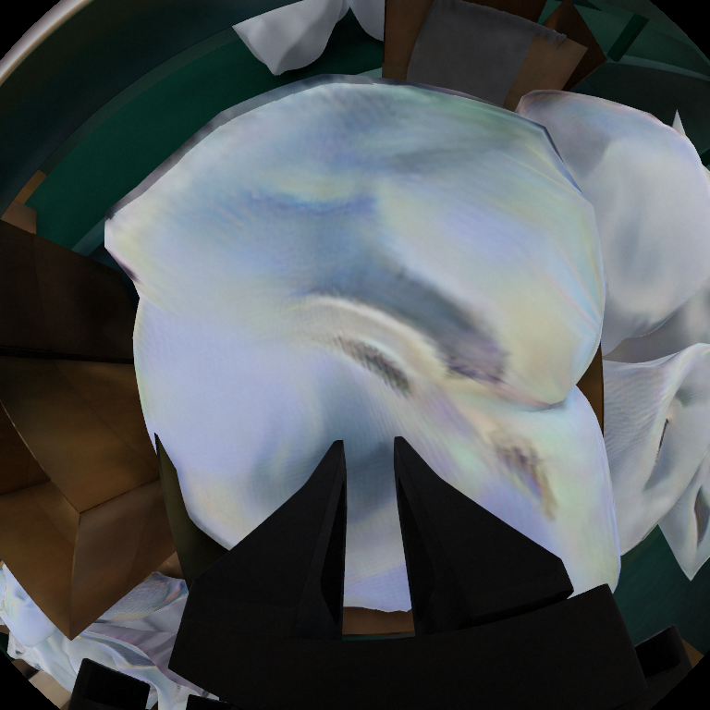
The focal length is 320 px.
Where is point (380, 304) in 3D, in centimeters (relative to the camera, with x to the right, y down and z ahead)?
(1.0, -1.9, 12.0)

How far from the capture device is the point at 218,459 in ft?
0.37

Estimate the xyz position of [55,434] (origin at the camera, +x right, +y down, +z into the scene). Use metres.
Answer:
(-0.205, 0.055, 0.144)

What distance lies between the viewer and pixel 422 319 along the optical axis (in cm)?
11.2

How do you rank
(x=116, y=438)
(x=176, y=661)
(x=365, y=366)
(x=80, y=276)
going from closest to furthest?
(x=176, y=661)
(x=365, y=366)
(x=116, y=438)
(x=80, y=276)

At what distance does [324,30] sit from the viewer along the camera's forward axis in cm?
32.9

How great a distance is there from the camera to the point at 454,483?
109 mm

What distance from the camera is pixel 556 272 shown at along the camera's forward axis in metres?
0.07

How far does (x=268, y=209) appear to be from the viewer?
0.07 metres

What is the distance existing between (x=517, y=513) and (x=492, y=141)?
0.397ft

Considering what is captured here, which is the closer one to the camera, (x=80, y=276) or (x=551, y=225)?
(x=551, y=225)

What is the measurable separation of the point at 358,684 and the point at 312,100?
10.2 centimetres

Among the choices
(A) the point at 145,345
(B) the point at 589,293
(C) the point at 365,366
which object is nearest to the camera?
(B) the point at 589,293

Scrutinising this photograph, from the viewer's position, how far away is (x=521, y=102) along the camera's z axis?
150 millimetres

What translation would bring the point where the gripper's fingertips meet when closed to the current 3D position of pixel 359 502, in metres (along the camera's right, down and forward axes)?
(-0.004, 0.024, 0.006)

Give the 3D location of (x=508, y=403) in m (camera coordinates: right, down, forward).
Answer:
(0.058, 0.018, 0.110)

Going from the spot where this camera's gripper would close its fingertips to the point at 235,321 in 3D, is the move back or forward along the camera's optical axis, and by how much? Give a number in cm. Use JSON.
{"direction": "back", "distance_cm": 2.4}

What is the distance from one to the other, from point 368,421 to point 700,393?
1.105 ft

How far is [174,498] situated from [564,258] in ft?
0.56

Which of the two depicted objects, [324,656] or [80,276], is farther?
[80,276]

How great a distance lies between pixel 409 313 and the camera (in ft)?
0.38

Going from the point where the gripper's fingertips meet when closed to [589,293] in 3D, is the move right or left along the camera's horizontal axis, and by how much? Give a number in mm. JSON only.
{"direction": "right", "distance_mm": 60}

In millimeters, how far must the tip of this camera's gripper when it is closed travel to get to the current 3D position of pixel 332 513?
42

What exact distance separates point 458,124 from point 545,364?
0.08 metres

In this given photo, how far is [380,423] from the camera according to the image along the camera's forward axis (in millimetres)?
116

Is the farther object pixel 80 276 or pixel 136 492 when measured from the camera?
pixel 80 276

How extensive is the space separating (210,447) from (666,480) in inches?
14.76
